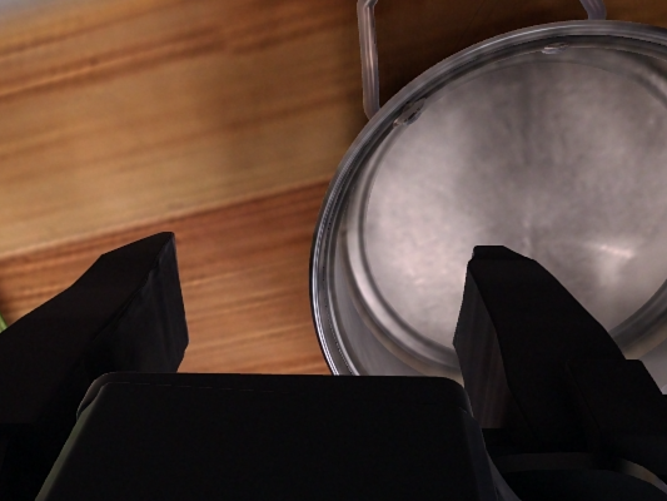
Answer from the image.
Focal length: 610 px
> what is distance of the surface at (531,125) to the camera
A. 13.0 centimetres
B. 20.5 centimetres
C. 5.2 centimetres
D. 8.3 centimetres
A
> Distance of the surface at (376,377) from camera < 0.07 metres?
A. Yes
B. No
A
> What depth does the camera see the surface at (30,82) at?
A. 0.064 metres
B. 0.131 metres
B
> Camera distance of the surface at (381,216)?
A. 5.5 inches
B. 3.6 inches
A
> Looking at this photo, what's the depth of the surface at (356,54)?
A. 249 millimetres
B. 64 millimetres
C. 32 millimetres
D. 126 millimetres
D
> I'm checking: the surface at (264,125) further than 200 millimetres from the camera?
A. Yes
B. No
B
